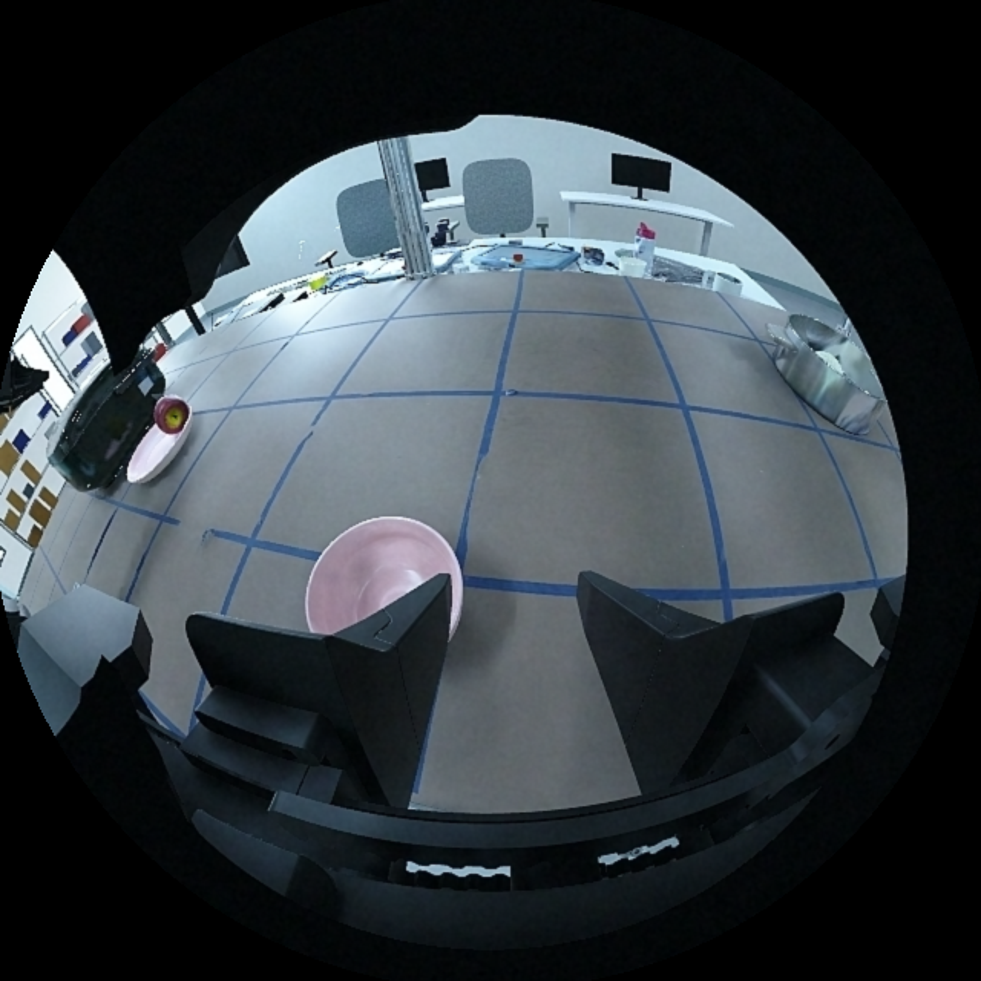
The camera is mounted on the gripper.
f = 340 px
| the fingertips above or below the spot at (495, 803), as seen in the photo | above |
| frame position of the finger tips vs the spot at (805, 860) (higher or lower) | higher |
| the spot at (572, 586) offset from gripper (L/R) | 59 millimeters right |
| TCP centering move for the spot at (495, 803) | 4 millimeters left and 200 millimeters down |
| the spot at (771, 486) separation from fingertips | 362 millimeters |
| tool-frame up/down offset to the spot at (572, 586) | 81 millimeters down |
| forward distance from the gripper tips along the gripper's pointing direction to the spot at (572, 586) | 144 millimeters |
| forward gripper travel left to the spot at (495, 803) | 19 millimeters |
